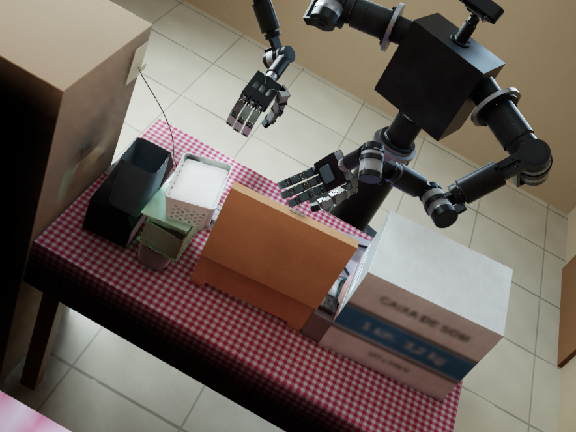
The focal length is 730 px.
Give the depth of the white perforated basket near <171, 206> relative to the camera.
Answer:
1.92 m
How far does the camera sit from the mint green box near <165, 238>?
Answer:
1.96 m
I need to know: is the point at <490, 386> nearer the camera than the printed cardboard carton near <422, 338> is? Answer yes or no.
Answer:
no
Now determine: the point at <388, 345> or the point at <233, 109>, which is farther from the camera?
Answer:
the point at <233, 109>
